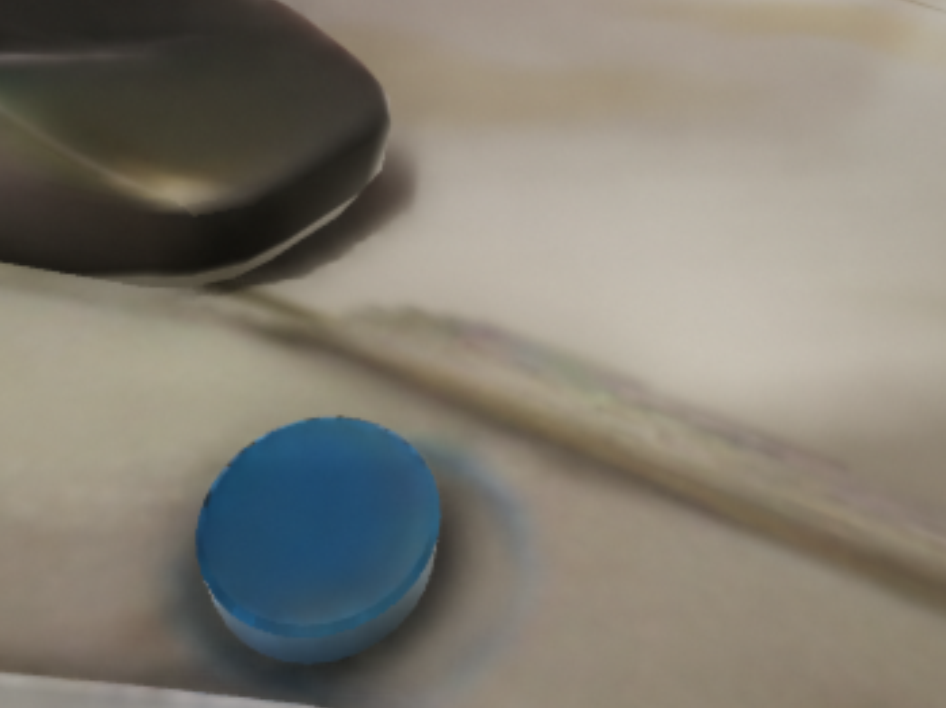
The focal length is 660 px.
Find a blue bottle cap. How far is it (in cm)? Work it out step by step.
Location: (283, 565)
Edges: (269, 431), (375, 642)
Size in the image = √((375 - 269)² + (642 - 431)²) = 236 px
Real size ≈ 3.0 cm
Depth = focal length × real size / size in the image = 660 × 3.0 / 236 = 8.4 cm
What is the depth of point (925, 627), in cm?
9.9
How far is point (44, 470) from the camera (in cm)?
9.1
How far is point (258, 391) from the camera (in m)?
0.106
